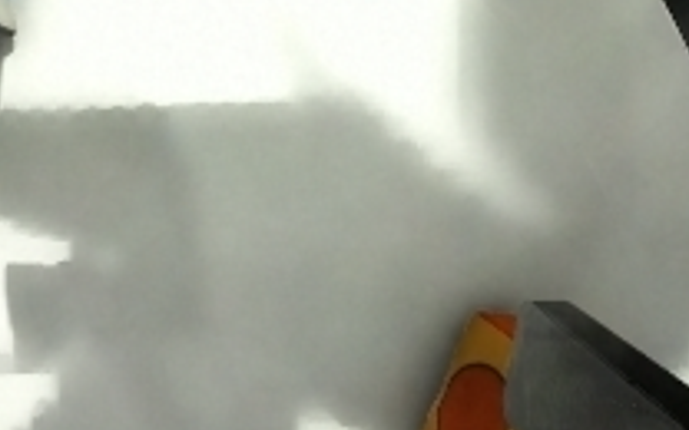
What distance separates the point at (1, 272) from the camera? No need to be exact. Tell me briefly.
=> Maybe 27 cm.
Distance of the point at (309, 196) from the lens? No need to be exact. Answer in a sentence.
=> I'd estimate 30 cm.
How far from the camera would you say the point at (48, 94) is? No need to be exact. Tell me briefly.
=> Around 26 cm.
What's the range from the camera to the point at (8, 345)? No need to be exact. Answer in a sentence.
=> The camera is 28 cm from the point at (8, 345).
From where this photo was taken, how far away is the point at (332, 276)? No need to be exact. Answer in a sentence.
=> I'd say 31 cm.
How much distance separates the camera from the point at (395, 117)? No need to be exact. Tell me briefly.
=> Approximately 30 cm.
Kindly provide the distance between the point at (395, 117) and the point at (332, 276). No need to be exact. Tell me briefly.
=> Around 7 cm, point to point.
